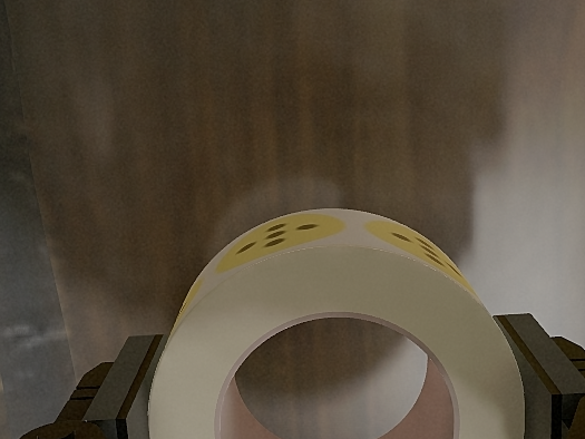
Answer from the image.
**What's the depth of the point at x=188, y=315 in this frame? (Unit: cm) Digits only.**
12.8

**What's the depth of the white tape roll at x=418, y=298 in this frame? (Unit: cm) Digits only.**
12.7

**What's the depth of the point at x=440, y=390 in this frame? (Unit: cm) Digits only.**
14.4

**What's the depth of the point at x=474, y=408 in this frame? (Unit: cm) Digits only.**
13.1

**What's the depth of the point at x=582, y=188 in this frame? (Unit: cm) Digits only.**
17.4

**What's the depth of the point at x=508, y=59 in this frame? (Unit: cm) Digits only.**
16.8

